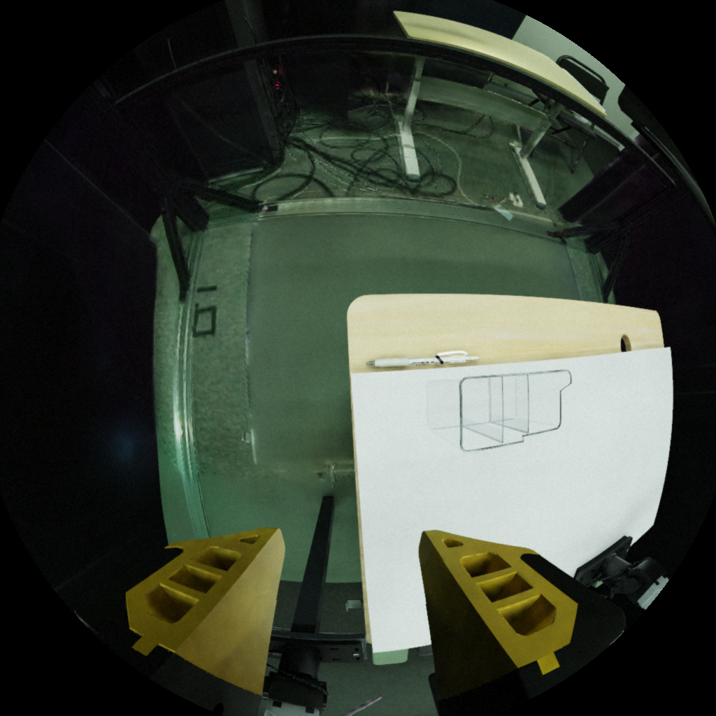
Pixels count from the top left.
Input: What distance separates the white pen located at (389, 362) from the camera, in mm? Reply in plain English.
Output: It's about 305 mm away.
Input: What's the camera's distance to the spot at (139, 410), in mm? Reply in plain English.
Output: 799 mm from the camera.
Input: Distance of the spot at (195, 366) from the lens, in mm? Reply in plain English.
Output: Depth: 934 mm.
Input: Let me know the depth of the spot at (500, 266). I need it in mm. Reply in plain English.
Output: 1002 mm from the camera.
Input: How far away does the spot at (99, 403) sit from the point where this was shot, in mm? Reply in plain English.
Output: 582 mm from the camera.
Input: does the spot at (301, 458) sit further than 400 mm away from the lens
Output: yes
